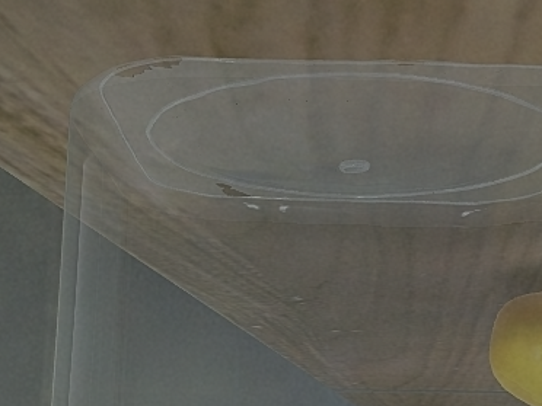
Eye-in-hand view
estimated depth of the spot at pixel (187, 18): 13.8 centimeters
depth of the spot at pixel (9, 352): 101.3 centimeters
camera depth of the spot at pixel (51, 272): 102.4 centimeters
sensor-to-spot at pixel (188, 32) distance: 14.3 centimeters
straight-line distance the spot at pixel (51, 272) to the spot at pixel (9, 352): 8.2 centimeters
